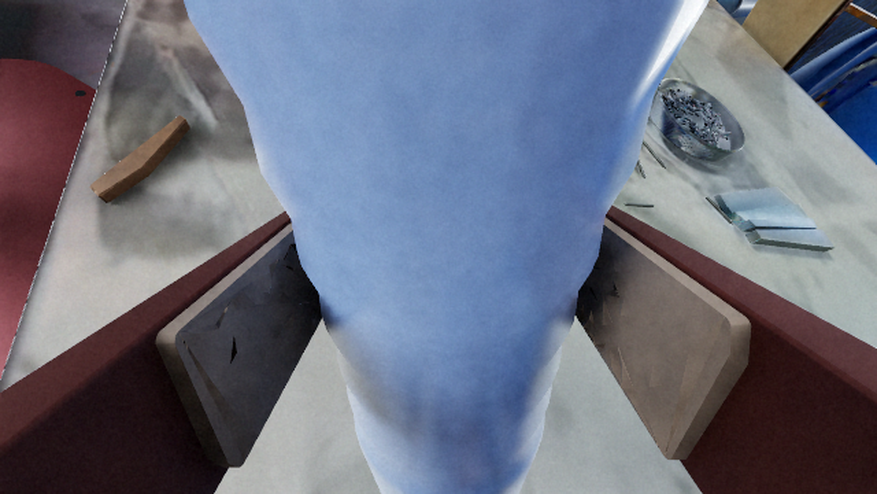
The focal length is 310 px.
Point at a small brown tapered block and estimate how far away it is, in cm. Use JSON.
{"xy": [140, 158], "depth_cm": 17.9}
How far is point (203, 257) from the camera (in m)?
0.172
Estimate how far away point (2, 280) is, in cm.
36.2
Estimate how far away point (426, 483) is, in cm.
7.0
